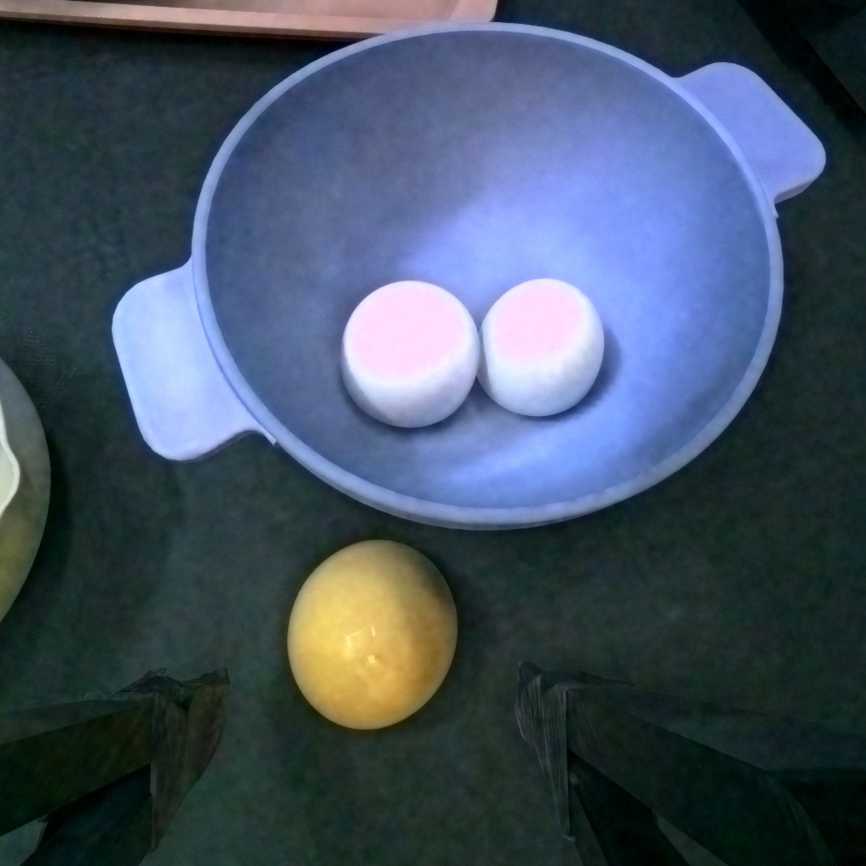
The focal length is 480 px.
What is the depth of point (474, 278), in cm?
15.4
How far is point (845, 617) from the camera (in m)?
0.129
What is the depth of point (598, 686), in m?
0.082
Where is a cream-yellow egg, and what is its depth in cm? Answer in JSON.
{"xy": [354, 661], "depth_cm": 9.4}
